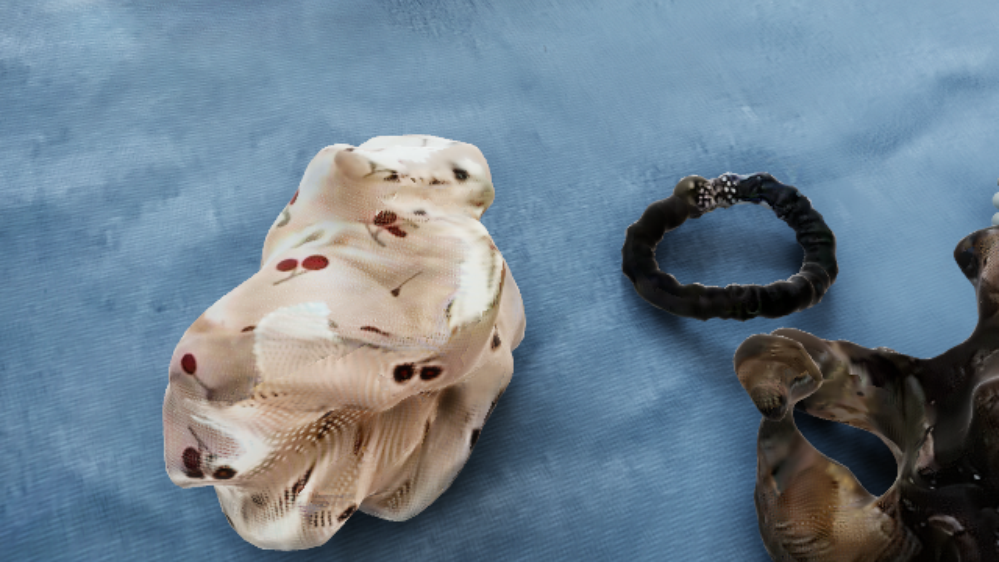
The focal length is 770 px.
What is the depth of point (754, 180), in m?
0.215
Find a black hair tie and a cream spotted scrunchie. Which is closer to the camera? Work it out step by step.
Black hair tie: pixel (796, 294), depth ≈ 19.7 cm
Cream spotted scrunchie: pixel (381, 242), depth ≈ 13.8 cm
Comparison: 13.8 < 19.7
Answer: cream spotted scrunchie
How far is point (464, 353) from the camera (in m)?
0.135
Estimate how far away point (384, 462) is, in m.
0.152
